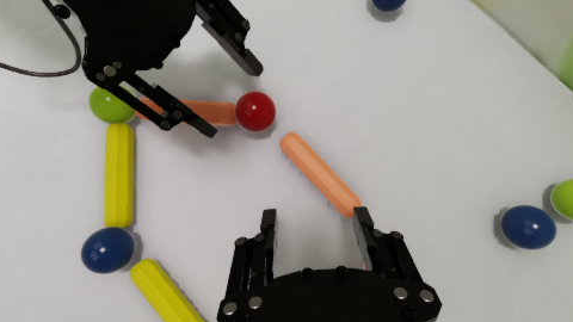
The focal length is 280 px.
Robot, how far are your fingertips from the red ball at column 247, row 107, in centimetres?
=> 9.7 centimetres
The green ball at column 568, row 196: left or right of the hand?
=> Right
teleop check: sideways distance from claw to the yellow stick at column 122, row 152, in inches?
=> Left by 5.9 inches
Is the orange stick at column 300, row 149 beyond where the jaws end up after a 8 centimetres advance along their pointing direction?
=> No
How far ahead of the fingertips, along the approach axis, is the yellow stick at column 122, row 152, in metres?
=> 0.062 metres
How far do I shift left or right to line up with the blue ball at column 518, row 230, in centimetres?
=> Right by 15.2 centimetres
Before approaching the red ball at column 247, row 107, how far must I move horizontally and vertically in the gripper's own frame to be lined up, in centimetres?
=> Left by 4.7 centimetres; up by 5.5 centimetres
